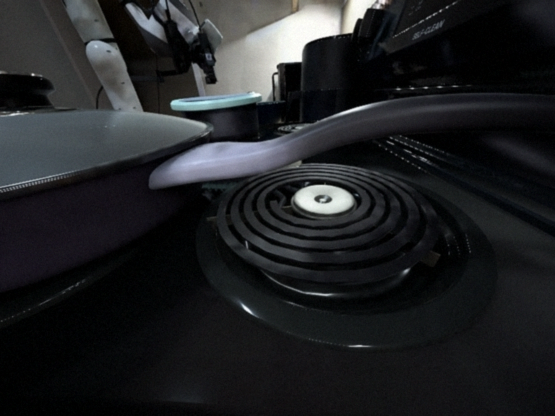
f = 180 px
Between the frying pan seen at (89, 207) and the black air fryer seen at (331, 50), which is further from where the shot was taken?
The black air fryer is further.
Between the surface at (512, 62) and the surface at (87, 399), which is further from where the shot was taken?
The surface at (512, 62) is further.
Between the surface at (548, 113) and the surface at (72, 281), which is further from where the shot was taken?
The surface at (72, 281) is further.
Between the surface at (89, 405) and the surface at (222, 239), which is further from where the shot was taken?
The surface at (222, 239) is further.
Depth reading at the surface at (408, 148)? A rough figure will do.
I'd estimate 30 centimetres.
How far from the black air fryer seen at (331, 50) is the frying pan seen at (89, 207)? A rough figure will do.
It comes to 74 centimetres.
